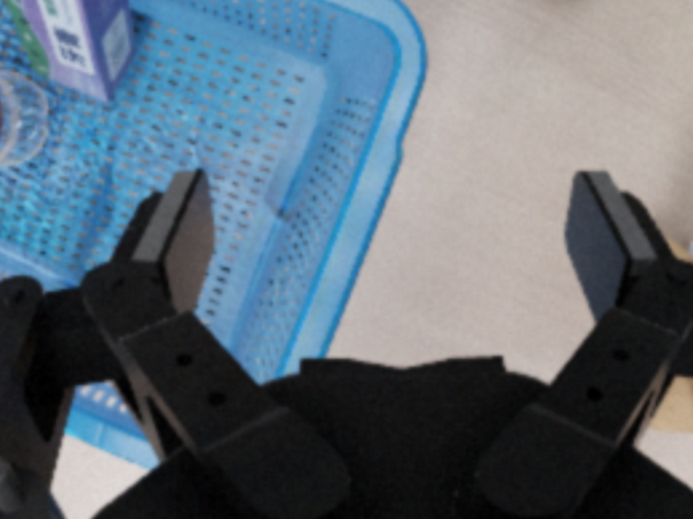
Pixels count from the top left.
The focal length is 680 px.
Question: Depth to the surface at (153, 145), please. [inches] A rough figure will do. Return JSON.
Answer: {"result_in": 16}

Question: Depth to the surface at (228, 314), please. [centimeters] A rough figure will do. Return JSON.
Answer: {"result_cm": 43}

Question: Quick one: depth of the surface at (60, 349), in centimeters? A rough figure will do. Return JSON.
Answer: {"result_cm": 11}

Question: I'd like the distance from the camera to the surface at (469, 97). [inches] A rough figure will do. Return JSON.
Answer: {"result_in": 16}

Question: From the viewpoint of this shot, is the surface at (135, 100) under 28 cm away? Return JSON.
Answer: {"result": false}

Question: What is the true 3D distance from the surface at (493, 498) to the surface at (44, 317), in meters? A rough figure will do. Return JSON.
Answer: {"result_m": 0.08}

